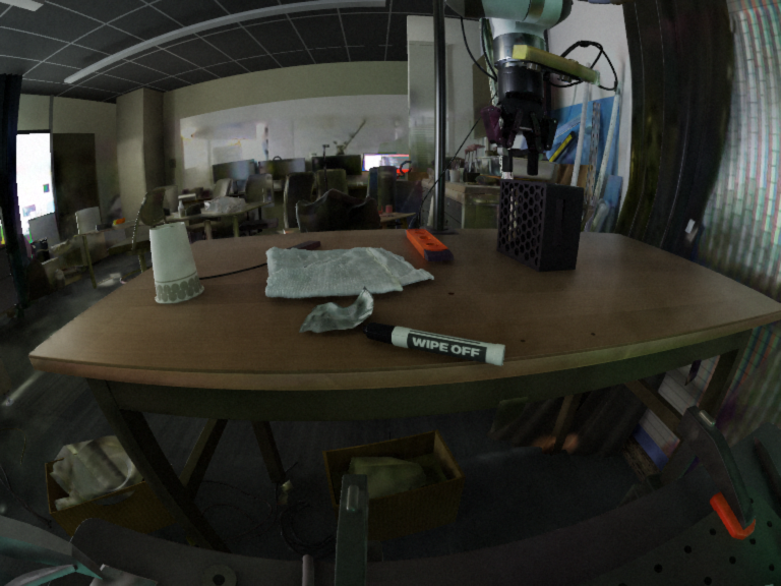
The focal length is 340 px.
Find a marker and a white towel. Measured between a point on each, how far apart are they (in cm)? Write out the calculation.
Marker: pixel (419, 338), depth ≈ 27.0 cm
White towel: pixel (286, 272), depth ≈ 40.3 cm
Gap in the image plane ≈ 16.4 cm
Depth gap = 40.3 - 27.0 = 13.3 cm
Total distance = sqrt(gap in the image plane^2 + depth gap^2) = sqrt(16.4^2 + 13.3^2) = 21.1 cm
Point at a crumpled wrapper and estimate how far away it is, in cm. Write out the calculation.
Position in the image: (322, 321)
Edge pixels: (299, 331), (373, 301)
Span in pixels = sqrt((373 - 299)^2 + (331 - 301)^2) = 80 px
Real span ≈ 7.8 cm
Distance = focal length * real span / span in pixels = 340 * 7.8 / 80 = 33.1 cm
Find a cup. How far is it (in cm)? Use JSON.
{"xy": [183, 280], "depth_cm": 38.1}
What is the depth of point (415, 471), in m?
0.84
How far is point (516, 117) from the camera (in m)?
0.44
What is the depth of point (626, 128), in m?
1.22
